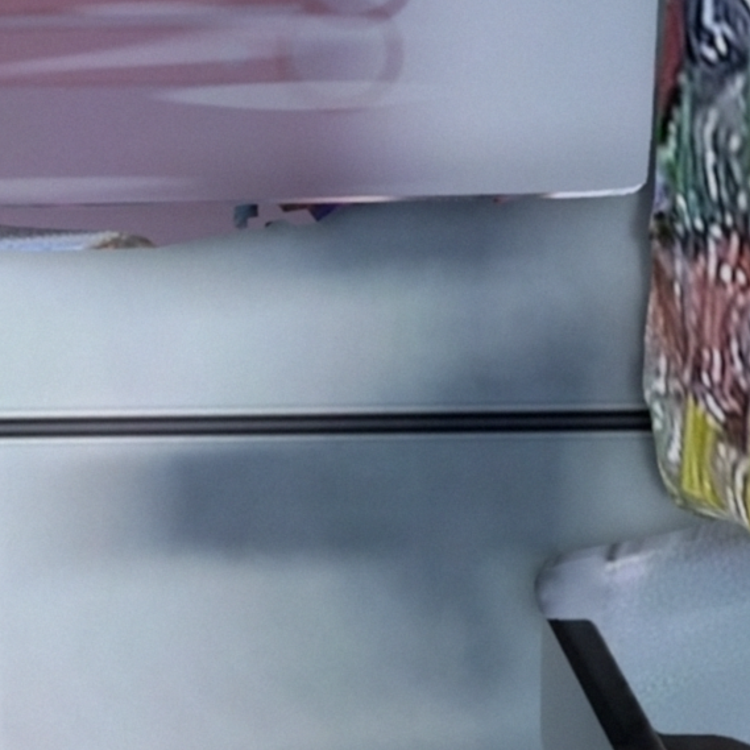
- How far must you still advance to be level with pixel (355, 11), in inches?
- ~5.3 in
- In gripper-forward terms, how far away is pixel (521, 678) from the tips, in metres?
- ~0.131 m
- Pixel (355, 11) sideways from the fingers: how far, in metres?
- 0.021 m to the right
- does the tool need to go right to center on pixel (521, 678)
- Yes
